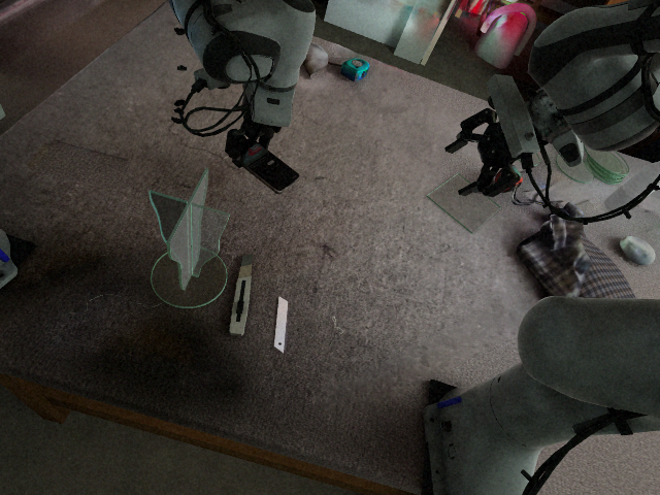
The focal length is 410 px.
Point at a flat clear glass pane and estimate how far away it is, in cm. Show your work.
Position in the image: (471, 213)
Opposite edges: (442, 184), (486, 220)
Size in pixels = sqrt((486 - 442)^2 + (220 - 184)^2) = 57 px
Actual size ≈ 14.6 cm
Distance = focal length * actual size / size in pixels = 410 * 14.6 / 57 = 105.0 cm
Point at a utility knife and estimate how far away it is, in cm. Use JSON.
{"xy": [239, 290], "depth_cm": 73.5}
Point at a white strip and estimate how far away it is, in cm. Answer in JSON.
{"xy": [282, 329], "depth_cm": 72.2}
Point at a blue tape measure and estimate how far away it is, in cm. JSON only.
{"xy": [354, 74], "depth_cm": 124.1}
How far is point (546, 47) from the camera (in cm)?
48.0
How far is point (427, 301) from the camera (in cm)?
84.4
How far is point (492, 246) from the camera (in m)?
0.992
